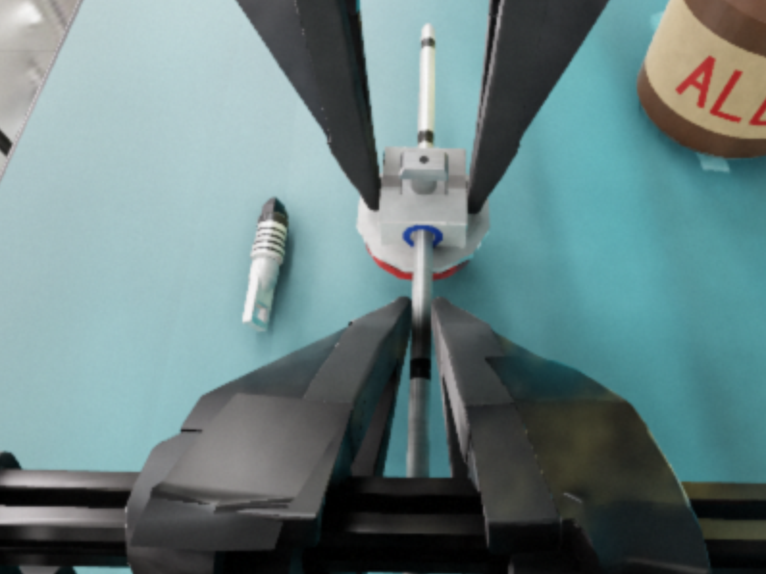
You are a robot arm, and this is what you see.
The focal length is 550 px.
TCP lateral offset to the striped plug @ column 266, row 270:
5.8 centimeters left
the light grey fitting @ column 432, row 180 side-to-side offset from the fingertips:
0.3 centimeters right
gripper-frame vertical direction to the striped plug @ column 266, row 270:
Down
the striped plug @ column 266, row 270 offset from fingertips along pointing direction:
3.9 centimeters
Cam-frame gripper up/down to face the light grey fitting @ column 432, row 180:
Up
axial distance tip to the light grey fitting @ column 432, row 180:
2.8 centimeters
